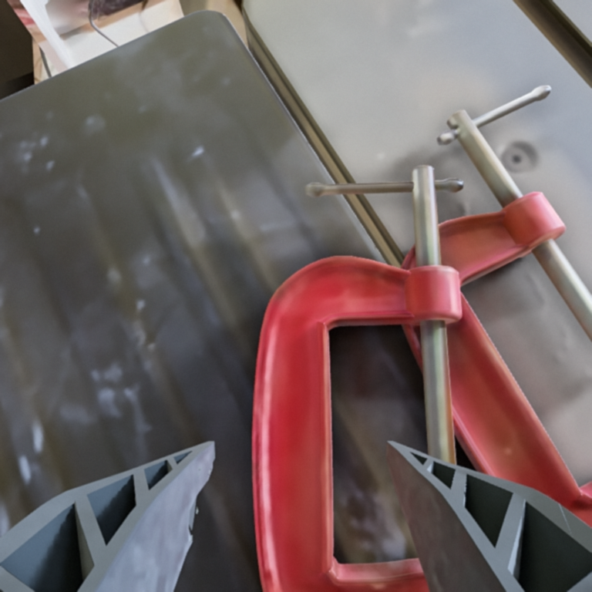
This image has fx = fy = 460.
Input: Along the line the hand is pointing, how far ahead of the fingertips does the surface at (341, 149) lie? Use inches. No need to be exact.
Output: Around 4 inches
Input: aligned with the surface at (240, 445) within 0.6 inches?
Output: No
Input: How far in front of the end effector tip, along its axis, is the surface at (240, 445)? Use inches. No need to be exact.
Output: Around 2 inches
Input: pointing at the surface at (237, 521): required horizontal and vertical move
Use inches. No need to be exact.
Output: Left 1 inch, then down 2 inches
Input: At what distance from the camera does the surface at (237, 521) appear? Use inches. No need to be exact.
Output: Around 6 inches
Input: am i left of the surface at (341, 149)
Output: Yes
